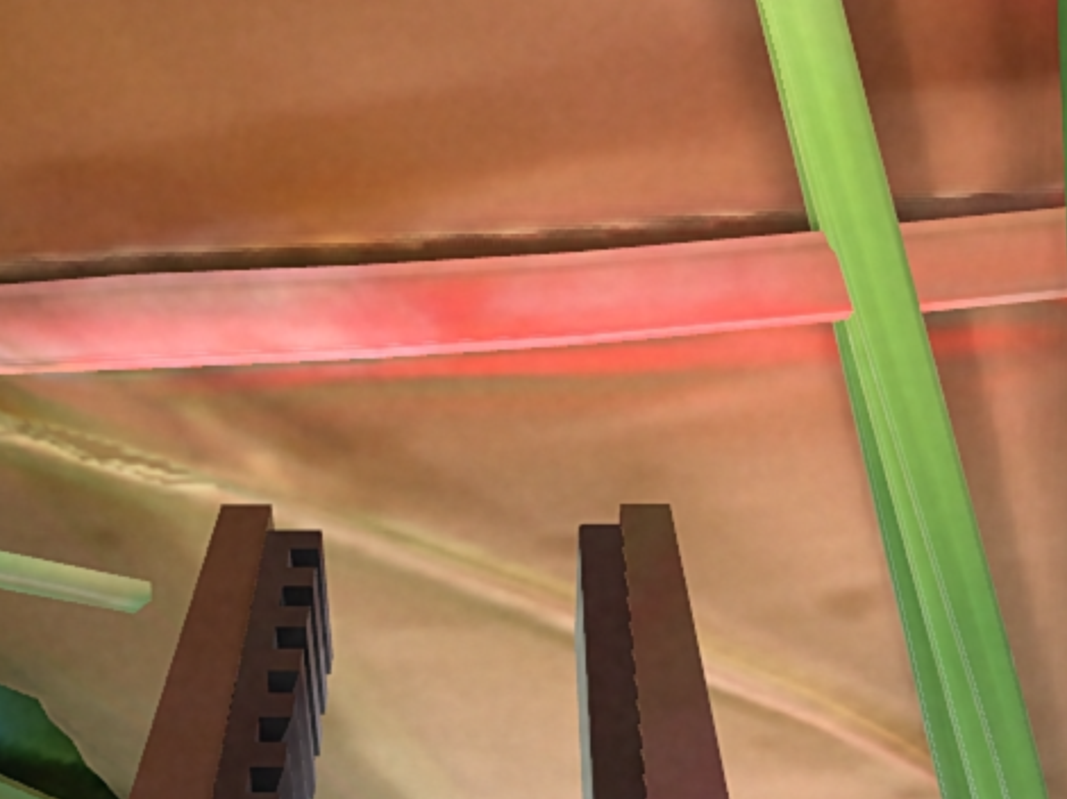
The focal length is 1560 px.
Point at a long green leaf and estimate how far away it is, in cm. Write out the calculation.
Pixel: (916, 416)
Edges: (858, 436), (948, 415)
Size in pixels = sqrt((948 - 858)^2 + (436 - 415)^2) = 92 px
Actual size: about 1.0 cm
Distance = focal length * actual size / size in pixels = 1560 * 1.0 / 92 = 17.0 cm
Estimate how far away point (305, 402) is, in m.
0.168
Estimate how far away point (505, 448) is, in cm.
17.3
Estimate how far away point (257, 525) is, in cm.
11.0
